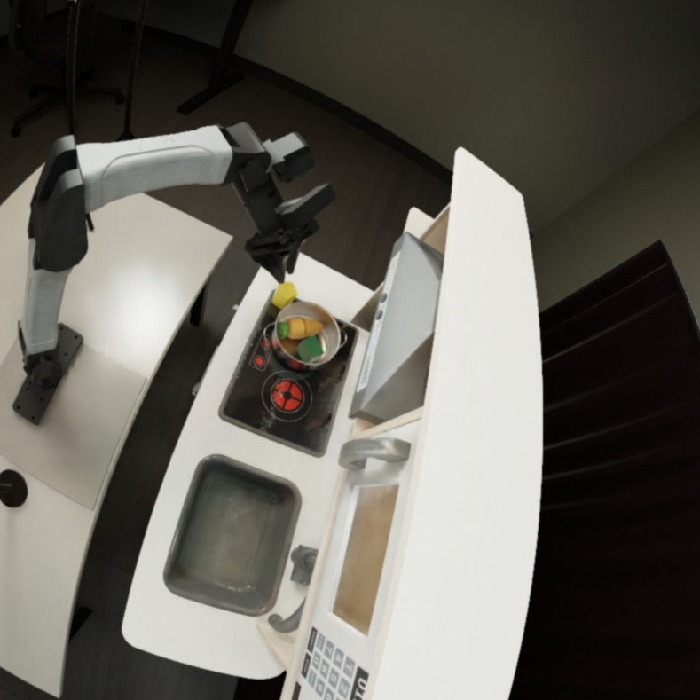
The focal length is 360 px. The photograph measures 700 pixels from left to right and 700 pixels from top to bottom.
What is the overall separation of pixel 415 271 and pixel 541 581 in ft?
3.336

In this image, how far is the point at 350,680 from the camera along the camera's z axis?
173 millimetres

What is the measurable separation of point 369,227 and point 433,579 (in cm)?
170.6

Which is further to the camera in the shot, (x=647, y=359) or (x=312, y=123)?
(x=312, y=123)

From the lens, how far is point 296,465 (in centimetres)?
57.8

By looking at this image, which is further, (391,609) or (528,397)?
(528,397)

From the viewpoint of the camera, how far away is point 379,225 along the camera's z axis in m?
1.756

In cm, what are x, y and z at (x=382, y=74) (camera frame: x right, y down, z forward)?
(16.4, -166.4, 171.9)

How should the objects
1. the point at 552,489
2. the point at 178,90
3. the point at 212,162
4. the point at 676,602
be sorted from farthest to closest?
the point at 178,90 → the point at 552,489 → the point at 676,602 → the point at 212,162

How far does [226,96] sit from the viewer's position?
167.1 centimetres

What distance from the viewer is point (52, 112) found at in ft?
3.663

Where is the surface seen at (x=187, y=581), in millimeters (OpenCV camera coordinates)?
(-262, 362, 447)

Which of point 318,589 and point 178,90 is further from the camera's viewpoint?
point 178,90

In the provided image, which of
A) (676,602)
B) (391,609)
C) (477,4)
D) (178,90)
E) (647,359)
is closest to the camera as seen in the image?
(391,609)

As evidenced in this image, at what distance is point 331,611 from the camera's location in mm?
248

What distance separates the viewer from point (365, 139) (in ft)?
6.749

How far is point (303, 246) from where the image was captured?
4.880 feet

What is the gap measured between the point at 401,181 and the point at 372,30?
3.228 feet

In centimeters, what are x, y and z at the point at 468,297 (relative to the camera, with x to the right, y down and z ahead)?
(10.4, -4.6, 30.2)

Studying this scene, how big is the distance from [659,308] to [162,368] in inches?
60.50

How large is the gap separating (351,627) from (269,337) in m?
0.509

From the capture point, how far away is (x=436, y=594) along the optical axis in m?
0.183

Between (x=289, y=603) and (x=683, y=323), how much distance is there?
116.1cm
